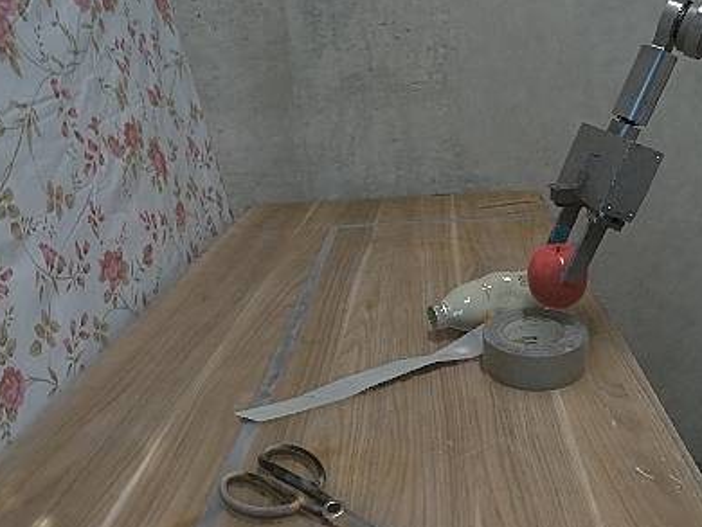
A straight line from pixel (332,24) to the grey duct tape roll at (519,337) would be 0.981 meters long.
In this photo, of pixel (533,8) and pixel (494,331), the one closer to the camera is pixel (494,331).
Comparing the grey duct tape roll at (519,337) with pixel (227,290), the object at greater depth is pixel (227,290).
Pixel (684,509) has a depth from the camera of 0.520 meters.
